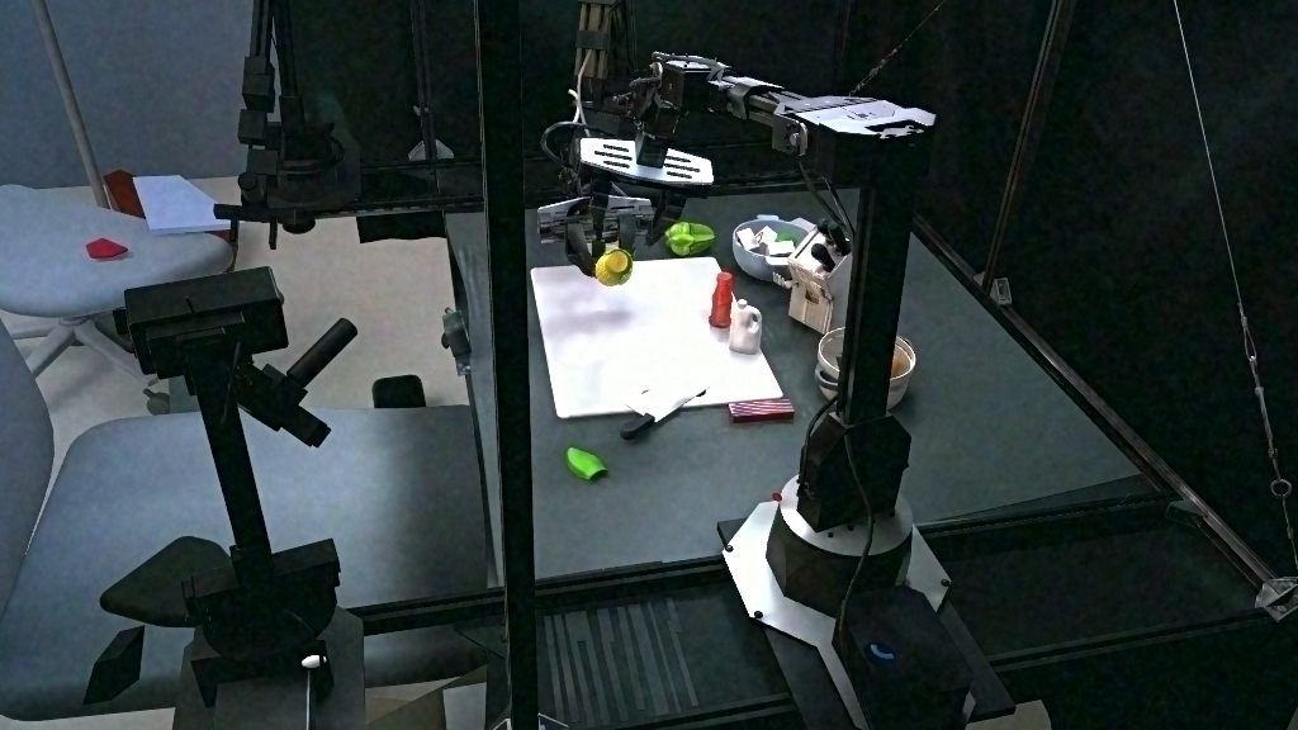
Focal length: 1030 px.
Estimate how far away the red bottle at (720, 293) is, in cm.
141.6
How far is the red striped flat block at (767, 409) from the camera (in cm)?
125.2
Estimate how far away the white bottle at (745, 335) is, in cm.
139.5
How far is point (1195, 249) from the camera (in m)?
1.098
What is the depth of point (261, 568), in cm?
80.8
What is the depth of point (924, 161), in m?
0.790
